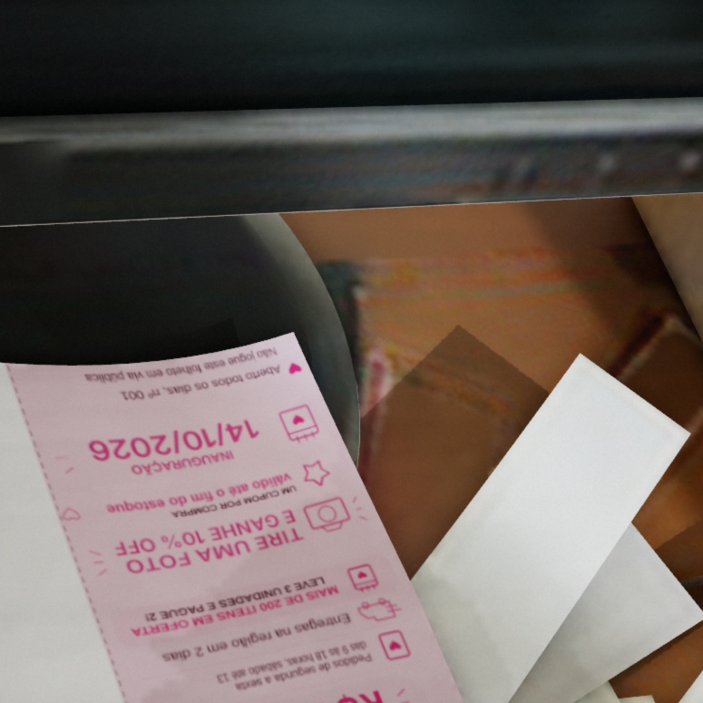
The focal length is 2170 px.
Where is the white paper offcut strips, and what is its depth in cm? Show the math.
Pixel: (553, 545)
Edge pixels: (468, 504), (587, 585)
Span in pixels = √((587 - 468)² + (585 - 504)²) = 144 px
Real span ≈ 2.5 cm
Depth = focal length · real span / span in pixels = 2170 · 2.5 / 144 = 37.7 cm
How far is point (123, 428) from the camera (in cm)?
36.1
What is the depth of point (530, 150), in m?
0.333
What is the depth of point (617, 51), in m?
0.326
